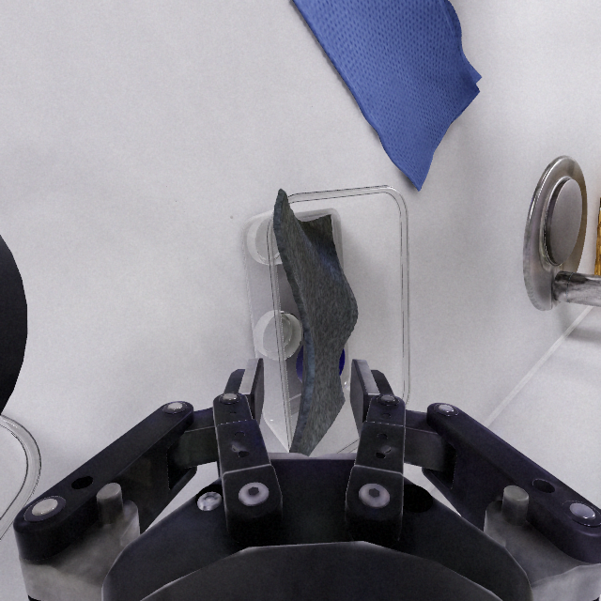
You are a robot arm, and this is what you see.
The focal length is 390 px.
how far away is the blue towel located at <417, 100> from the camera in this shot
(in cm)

32.2 cm.

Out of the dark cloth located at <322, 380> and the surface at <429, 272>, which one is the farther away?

The surface at <429, 272>.

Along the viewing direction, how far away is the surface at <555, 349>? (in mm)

627 mm.

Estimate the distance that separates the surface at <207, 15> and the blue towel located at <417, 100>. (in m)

0.186 m.

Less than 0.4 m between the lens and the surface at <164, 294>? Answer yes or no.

Yes.

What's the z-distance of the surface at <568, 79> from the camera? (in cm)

51.1 cm.

